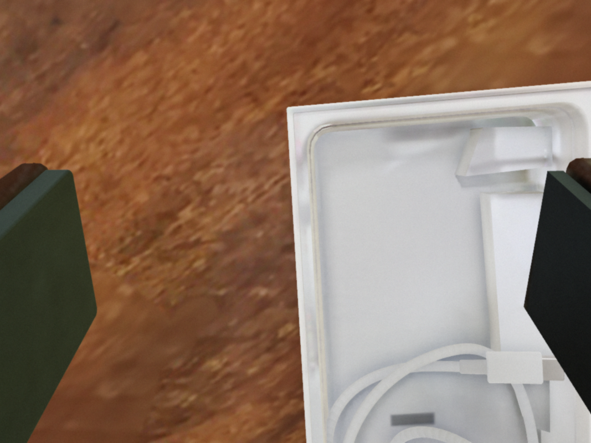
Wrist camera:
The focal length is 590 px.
Question: what is distance of the white charging cable seen at x=525, y=372 to the camera
Report lengths in millimeters. Digits only.
Answer: 192

Question: Given 100 mm, is pixel x=512, y=292 nearer the camera than that?
Answer: No.

Question: Let me know the depth of pixel x=344, y=354. Report lengths in millimeters. Digits only.
Answer: 217

Question: Give the depth of pixel x=441, y=267 relative to the camera. Report lengths in millimeters. Digits only.
Answer: 213

Question: camera to pixel x=322, y=173 longer than camera to pixel x=289, y=144?
Answer: Yes.

